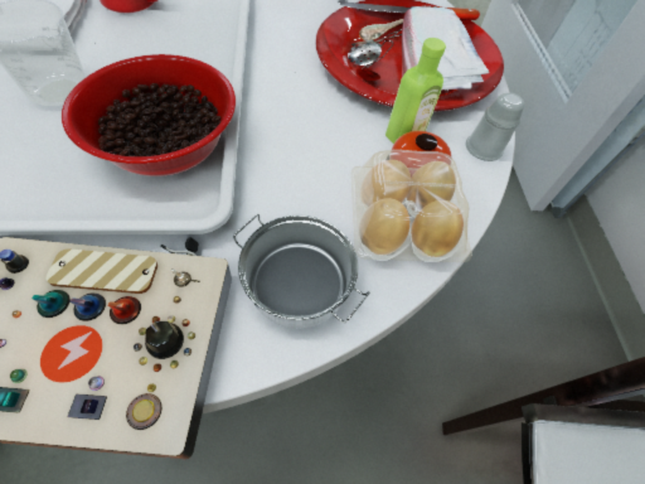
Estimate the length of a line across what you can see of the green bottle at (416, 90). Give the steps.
Physical size: about 4.5 cm
Edges: (399, 84), (438, 99)
Size in the image = sqrt((438 - 399)^2 + (99 - 84)^2) = 42 px
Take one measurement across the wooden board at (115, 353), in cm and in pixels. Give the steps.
Physical size: about 15.4 cm
Edges: (115, 248), (115, 453)
Size in the image = 453 - 248 = 205 px
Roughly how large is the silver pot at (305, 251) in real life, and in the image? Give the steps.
Physical size: about 9.9 cm
Edges: (239, 275), (357, 263)
Size in the image = sqrt((357 - 239)^2 + (275 - 263)^2) = 119 px
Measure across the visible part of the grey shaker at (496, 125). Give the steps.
Physical size: about 3.8 cm
Edges: (481, 117), (512, 134)
Size in the image = sqrt((512 - 481)^2 + (134 - 117)^2) = 35 px
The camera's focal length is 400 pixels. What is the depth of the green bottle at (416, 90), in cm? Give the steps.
Depth = focal length * physical size / size in the image = 400 * 4.5 / 42 = 42.9 cm
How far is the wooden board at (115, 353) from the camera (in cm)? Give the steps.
Depth = focal length * physical size / size in the image = 400 * 15.4 / 205 = 30.0 cm
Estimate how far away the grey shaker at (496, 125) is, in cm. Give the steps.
Depth = focal length * physical size / size in the image = 400 * 3.8 / 35 = 43.4 cm
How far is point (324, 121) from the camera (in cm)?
48.2
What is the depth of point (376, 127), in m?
0.48
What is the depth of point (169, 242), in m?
0.38
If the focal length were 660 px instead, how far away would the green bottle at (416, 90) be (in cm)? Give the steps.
Depth = focal length * physical size / size in the image = 660 * 4.5 / 42 = 70.7 cm
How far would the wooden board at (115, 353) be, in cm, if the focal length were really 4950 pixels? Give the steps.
Depth = focal length * physical size / size in the image = 4950 * 15.4 / 205 = 371.9 cm
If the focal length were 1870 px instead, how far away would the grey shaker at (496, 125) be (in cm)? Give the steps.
Depth = focal length * physical size / size in the image = 1870 * 3.8 / 35 = 203.0 cm
